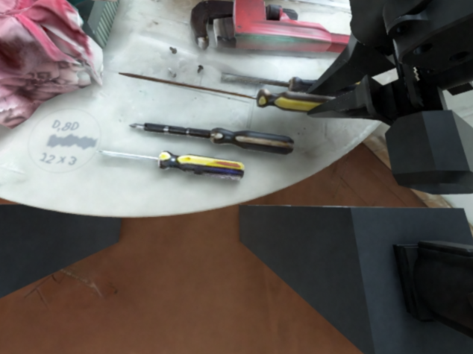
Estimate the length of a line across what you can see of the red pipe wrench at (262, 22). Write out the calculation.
Actual size ≈ 16.7 cm
Edges: (190, 21), (321, 24)
Size in pixels = √((321 − 190)² + (24 − 21)²) = 131 px
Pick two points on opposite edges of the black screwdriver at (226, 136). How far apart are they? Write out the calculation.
Actual size ≈ 17.3 cm
Edges: (133, 123), (293, 146)
Size in pixels = √((293 − 133)² + (146 − 123)²) = 162 px
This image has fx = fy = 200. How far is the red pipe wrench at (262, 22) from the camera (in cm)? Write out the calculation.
Distance = focal length × actual size ÷ size in pixels = 200 × 16.7 ÷ 131 = 25.5 cm
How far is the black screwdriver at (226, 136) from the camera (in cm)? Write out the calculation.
Distance = focal length × actual size ÷ size in pixels = 200 × 17.3 ÷ 162 = 21.4 cm
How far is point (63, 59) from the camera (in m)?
0.186
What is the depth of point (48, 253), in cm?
40.7
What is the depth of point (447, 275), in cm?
17.1
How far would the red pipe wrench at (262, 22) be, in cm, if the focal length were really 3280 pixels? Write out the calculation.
Distance = focal length × actual size ÷ size in pixels = 3280 × 16.7 ÷ 131 = 418.1 cm
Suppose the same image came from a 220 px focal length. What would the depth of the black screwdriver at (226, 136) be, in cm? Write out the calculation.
Distance = focal length × actual size ÷ size in pixels = 220 × 17.3 ÷ 162 = 23.5 cm
